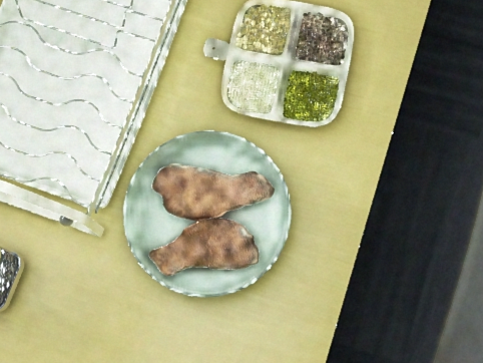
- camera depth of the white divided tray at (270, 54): 1.156 m
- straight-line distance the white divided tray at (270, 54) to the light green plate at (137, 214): 0.269 m
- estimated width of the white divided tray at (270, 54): 0.187 m
